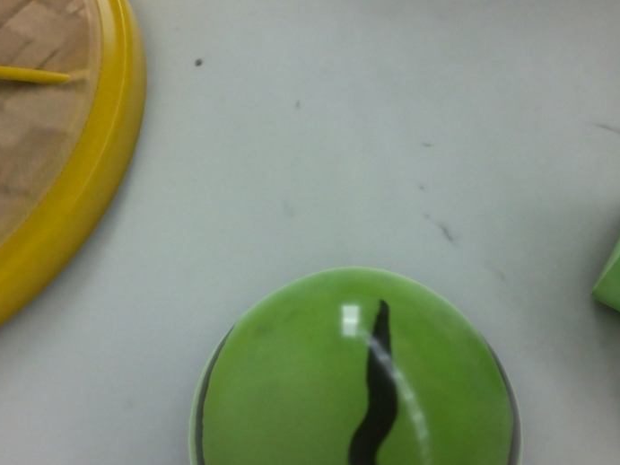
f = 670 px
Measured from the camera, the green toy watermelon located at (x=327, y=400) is 0.13 m away.
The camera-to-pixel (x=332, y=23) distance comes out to 0.26 m.
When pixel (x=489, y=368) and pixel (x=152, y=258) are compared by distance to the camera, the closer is pixel (x=489, y=368).
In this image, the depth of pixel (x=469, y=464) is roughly 0.13 m.
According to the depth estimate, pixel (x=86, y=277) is 0.23 m from the camera.
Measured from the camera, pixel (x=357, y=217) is 0.23 m away.
